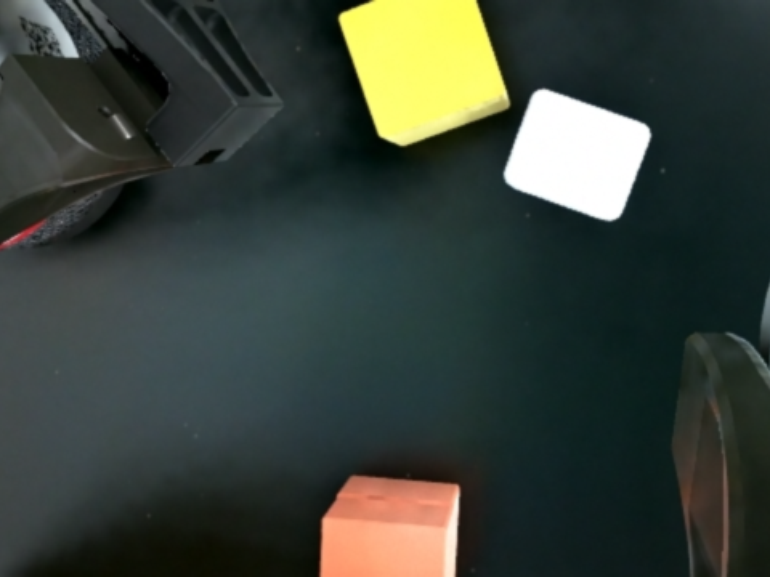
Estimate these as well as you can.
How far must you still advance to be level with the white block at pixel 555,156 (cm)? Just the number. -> 11.1
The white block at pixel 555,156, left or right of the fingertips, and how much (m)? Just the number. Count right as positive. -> -0.011
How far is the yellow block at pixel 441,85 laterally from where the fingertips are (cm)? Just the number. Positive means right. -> -4.0
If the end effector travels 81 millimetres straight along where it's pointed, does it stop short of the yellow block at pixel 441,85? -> yep
